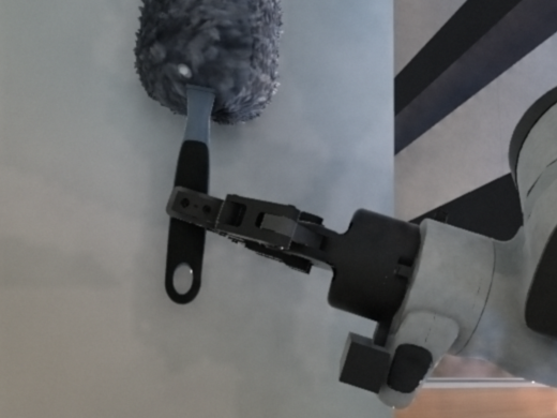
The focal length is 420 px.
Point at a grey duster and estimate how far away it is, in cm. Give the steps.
Position in the image: (230, 66)
Edges: (135, 54), (277, 57)
Apparent span = √((277 − 135)² + (57 − 54)²) = 142 px
Physical span ≈ 10.8 cm
Depth = focal length × physical span / apparent span = 420 × 10.8 / 142 = 31.9 cm
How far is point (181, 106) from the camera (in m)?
0.336
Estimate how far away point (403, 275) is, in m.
0.270
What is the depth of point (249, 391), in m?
0.368
